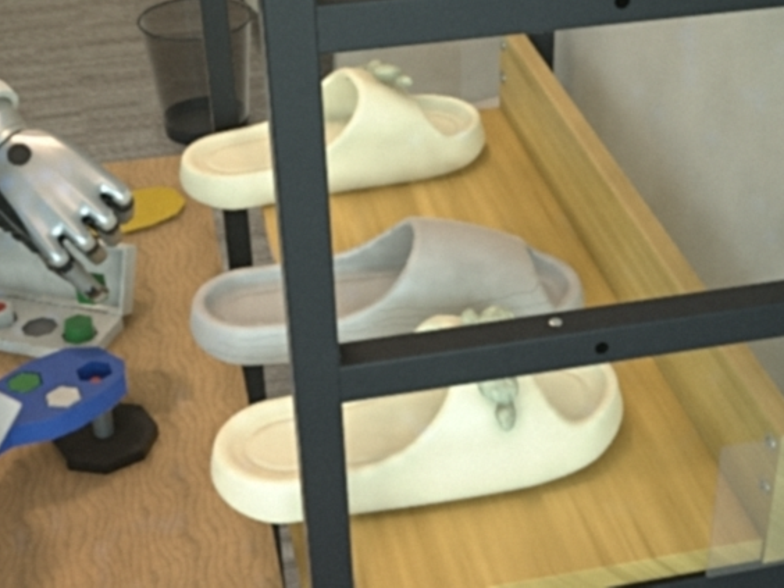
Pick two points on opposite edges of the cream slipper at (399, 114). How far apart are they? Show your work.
Actual span ≈ 9.4 cm
Endpoints: (392, 65), (409, 180)
Span in the image = √((409 - 392)² + (180 - 65)²) = 116 px
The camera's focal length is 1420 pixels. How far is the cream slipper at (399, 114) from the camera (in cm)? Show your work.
Depth = focal length · actual span / span in the image = 1420 · 9.4 / 116 = 115.1 cm
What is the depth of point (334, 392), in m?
0.672
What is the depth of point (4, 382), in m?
0.978
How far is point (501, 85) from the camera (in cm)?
127.0
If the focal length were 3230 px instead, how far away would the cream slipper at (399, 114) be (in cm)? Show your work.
Depth = focal length · actual span / span in the image = 3230 · 9.4 / 116 = 261.7 cm
